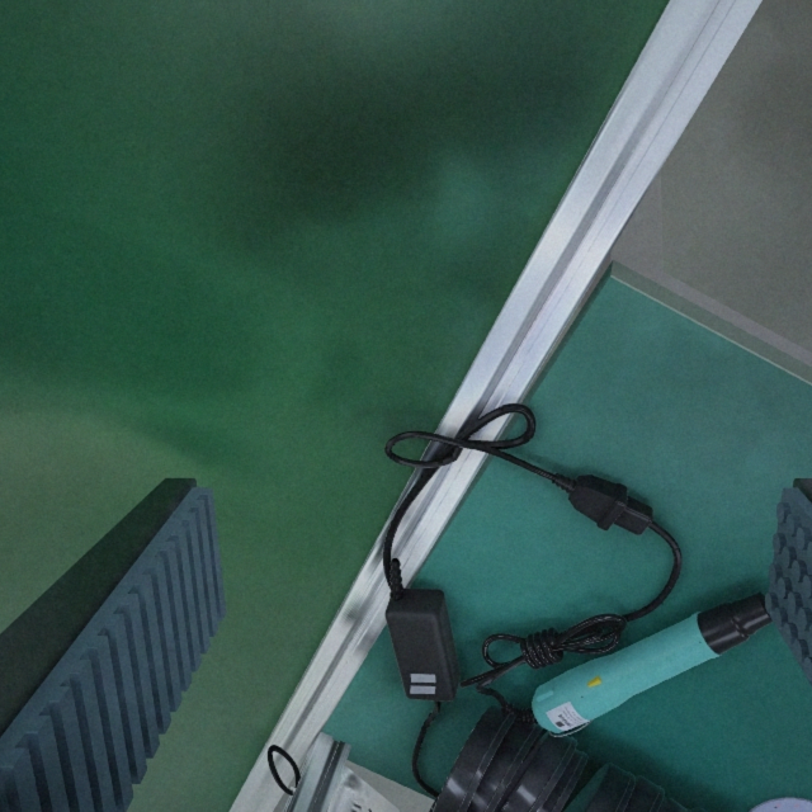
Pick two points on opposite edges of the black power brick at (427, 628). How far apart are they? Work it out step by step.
Real size ≈ 5.0 cm
Opposite edges: (390, 636), (450, 624)
Size in pixels = √((450 - 390)² + (636 - 624)²) = 61 px
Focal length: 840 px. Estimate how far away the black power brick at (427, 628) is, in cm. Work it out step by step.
Depth = focal length × real size / size in pixels = 840 × 5.0 / 61 = 68.9 cm
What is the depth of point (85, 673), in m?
0.09
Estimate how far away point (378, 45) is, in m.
0.48
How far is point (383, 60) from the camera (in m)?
0.49
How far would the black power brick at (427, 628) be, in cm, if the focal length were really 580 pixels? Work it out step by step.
Depth = focal length × real size / size in pixels = 580 × 5.0 / 61 = 47.5 cm
